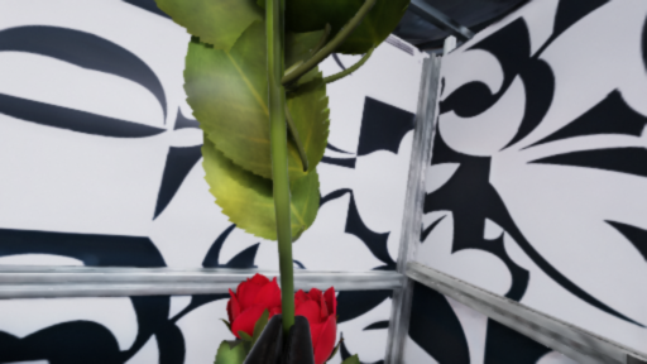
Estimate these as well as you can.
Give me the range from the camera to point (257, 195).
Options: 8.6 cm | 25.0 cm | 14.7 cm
8.6 cm
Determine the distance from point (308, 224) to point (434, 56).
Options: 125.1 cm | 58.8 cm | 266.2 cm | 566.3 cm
58.8 cm
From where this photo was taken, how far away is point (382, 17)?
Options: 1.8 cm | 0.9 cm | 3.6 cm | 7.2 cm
7.2 cm
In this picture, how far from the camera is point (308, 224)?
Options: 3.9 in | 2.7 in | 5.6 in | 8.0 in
3.9 in
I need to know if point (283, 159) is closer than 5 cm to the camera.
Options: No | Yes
No
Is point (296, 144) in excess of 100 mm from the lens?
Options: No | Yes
No
